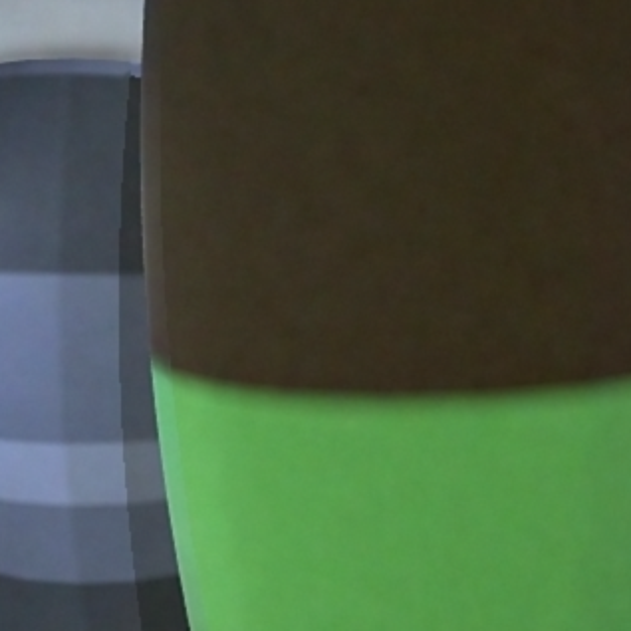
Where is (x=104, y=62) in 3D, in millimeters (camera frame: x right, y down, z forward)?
(-57, -64, 169)

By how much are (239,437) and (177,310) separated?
12 mm

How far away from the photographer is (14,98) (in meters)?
0.164

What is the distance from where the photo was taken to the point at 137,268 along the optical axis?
0.570ft

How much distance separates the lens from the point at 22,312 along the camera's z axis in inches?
6.60

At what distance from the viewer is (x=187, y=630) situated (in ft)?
0.610

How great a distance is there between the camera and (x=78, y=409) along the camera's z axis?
0.560 ft

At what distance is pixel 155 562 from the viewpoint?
0.179m

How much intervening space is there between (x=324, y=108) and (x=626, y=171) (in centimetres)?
2.2

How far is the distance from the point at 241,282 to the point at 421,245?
0.014m

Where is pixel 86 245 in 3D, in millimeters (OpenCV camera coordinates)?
(-57, -17, 169)

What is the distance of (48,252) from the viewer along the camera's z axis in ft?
0.548

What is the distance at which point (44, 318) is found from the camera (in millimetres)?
168

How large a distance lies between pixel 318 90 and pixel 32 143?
0.463 feet

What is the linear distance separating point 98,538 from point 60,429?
30 mm

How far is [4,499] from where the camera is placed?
0.171 metres

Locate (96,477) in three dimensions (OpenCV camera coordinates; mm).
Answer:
(-57, 41, 173)

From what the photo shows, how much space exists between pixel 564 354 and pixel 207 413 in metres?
0.028
